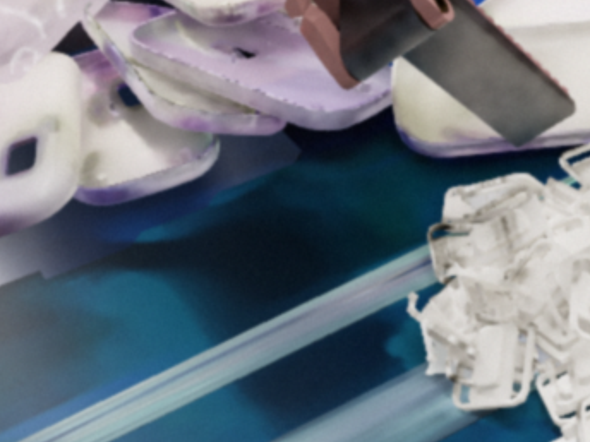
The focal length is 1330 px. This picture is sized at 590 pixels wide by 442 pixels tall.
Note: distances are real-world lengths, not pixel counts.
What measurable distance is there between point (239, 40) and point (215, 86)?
0.046 meters

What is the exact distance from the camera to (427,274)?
1.131ft

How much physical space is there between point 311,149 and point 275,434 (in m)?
0.119

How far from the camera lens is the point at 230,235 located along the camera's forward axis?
1.220 feet

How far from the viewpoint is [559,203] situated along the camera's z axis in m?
0.339

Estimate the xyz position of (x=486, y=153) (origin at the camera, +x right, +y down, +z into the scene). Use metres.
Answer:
(0.056, -0.020, 0.387)

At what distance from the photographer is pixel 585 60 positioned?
40.2 centimetres

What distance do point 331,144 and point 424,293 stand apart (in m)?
0.079

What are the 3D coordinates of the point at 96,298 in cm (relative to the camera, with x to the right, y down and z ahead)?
(-5.3, 2.1, 35.7)

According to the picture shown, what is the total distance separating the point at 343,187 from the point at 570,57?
8.3 centimetres

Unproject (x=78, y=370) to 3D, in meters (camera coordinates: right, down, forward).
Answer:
(-0.054, 0.037, 0.335)

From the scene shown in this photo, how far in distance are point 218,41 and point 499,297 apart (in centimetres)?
16.5

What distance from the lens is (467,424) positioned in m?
0.299

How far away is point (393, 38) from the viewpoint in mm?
304

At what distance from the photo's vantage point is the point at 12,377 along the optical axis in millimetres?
336

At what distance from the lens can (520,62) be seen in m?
0.338

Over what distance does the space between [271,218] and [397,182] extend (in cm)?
3.8

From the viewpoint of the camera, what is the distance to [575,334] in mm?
293

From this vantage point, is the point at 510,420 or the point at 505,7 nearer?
the point at 510,420
